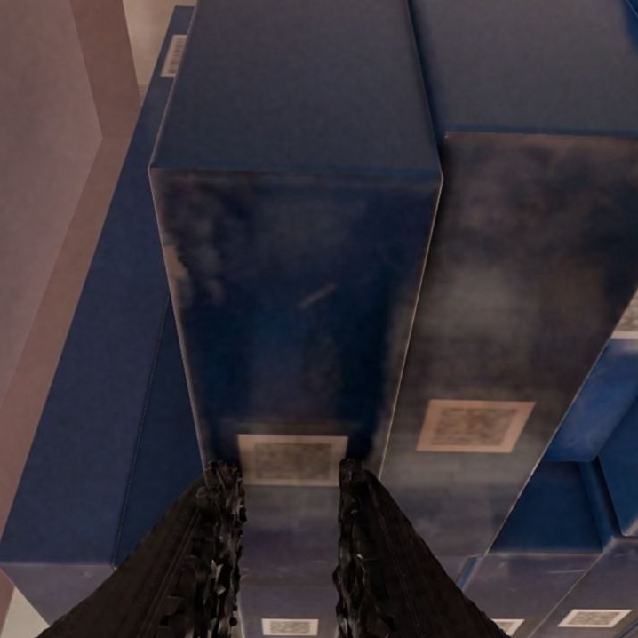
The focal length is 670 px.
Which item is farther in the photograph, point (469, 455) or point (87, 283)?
point (87, 283)

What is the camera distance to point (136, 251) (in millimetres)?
215

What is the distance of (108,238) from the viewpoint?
0.219 meters

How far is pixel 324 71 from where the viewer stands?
7.1 centimetres

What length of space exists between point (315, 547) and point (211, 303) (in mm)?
64

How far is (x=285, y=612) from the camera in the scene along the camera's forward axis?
0.173 m

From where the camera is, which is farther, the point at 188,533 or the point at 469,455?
the point at 469,455

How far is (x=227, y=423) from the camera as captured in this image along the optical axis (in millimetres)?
89

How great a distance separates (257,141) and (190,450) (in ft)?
0.395

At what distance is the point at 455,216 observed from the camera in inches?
2.70

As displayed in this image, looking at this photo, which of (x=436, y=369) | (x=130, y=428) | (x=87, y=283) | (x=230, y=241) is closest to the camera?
(x=230, y=241)

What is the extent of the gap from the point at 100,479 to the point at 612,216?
135 mm

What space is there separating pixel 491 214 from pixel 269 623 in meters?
0.148

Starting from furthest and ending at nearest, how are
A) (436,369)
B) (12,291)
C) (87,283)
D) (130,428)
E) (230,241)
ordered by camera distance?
(12,291)
(87,283)
(130,428)
(436,369)
(230,241)

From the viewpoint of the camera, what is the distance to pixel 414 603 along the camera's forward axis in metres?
0.060

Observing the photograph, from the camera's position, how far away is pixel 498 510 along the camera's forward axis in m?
0.120

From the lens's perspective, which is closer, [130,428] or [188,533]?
[188,533]

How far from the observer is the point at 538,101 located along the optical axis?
65mm

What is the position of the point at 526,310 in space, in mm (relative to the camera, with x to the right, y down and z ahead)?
(25, -1, 80)

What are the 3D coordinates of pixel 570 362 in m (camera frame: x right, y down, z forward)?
(0.033, 0.006, 0.087)

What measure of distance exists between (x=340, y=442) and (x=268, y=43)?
0.052 m

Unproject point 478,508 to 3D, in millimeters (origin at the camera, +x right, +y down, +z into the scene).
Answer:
(29, 34, 120)

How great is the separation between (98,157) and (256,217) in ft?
1.128
